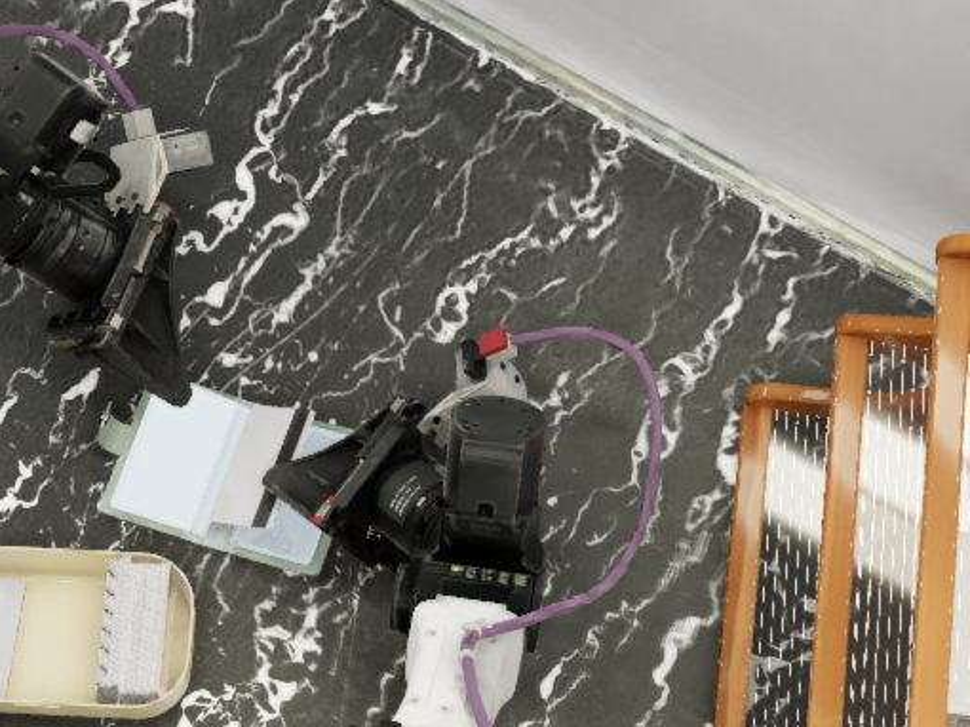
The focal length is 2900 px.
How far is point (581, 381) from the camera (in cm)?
194.9
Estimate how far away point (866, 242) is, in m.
2.00
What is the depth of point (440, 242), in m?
1.99
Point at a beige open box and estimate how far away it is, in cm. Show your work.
Location: (50, 604)
Endpoints: (40, 713), (48, 548)
Span in the image = sqrt((48 - 40)^2 + (713 - 548)^2) = 165 px
Real span ≈ 10.5 cm
Distance from the camera = focal length * real span / span in the image = 2900 * 10.5 / 165 = 184.5 cm
